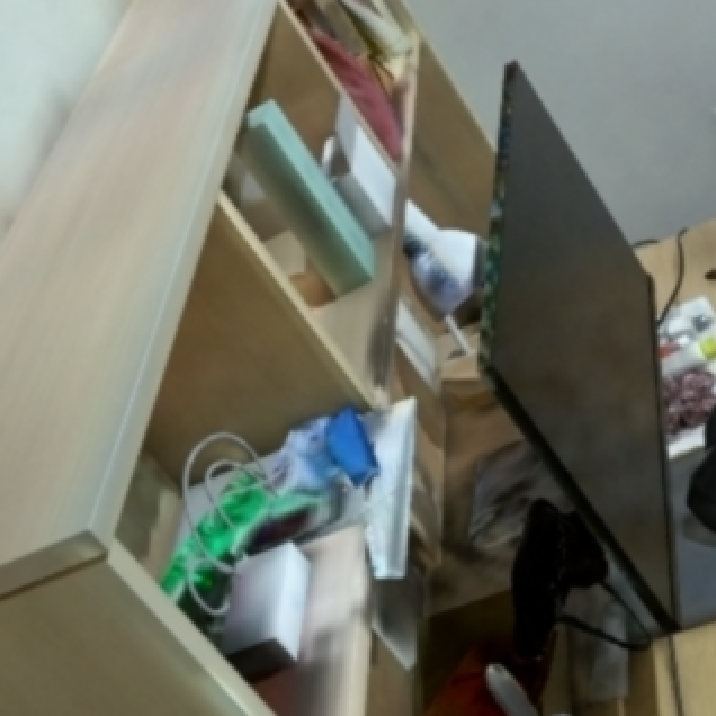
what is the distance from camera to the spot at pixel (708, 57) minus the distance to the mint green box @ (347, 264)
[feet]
4.2 feet

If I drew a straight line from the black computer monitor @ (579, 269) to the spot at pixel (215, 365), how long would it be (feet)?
1.5 feet

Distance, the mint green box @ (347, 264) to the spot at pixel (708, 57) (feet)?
5.0 feet

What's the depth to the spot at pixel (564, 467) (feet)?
3.9 feet

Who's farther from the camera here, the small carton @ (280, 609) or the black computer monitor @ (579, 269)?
the black computer monitor

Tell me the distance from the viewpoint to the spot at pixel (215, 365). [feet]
3.9 feet

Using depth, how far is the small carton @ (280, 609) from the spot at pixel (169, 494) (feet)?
0.9 feet

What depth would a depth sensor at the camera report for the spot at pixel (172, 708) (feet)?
2.7 feet

